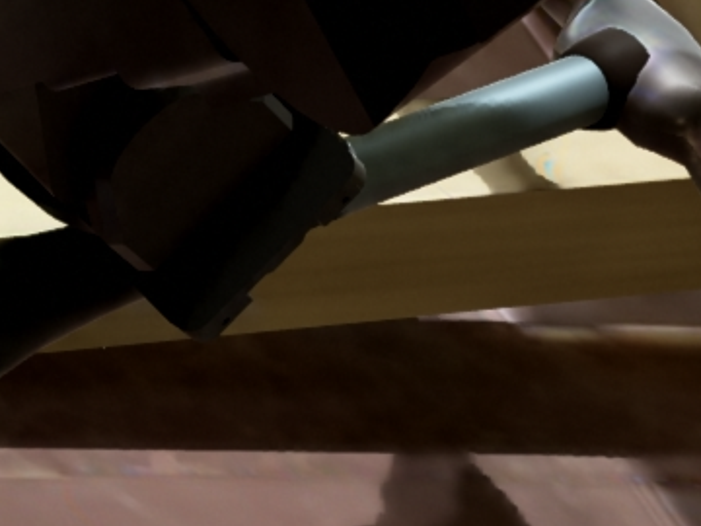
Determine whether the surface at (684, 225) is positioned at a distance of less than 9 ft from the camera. yes
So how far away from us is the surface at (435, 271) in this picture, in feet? 6.1 ft
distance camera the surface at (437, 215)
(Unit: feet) 6.0 ft
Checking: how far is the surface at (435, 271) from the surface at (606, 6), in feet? 0.3 ft
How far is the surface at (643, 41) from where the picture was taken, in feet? 6.0 ft
